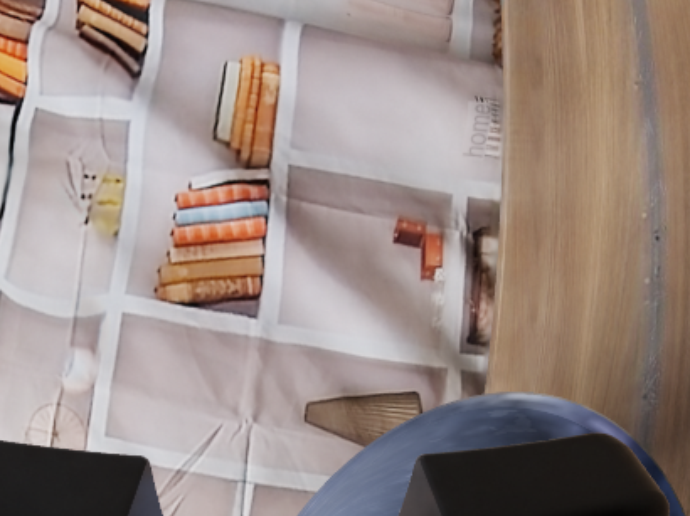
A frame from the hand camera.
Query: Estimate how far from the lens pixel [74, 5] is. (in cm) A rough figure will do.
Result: approximately 61 cm
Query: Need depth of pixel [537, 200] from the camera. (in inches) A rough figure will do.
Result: approximately 22 in
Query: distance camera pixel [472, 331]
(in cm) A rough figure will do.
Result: approximately 64 cm
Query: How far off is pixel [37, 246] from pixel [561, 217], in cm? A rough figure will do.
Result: approximately 50 cm
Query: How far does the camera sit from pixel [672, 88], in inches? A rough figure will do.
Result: approximately 14 in
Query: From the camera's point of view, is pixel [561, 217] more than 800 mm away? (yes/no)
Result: no
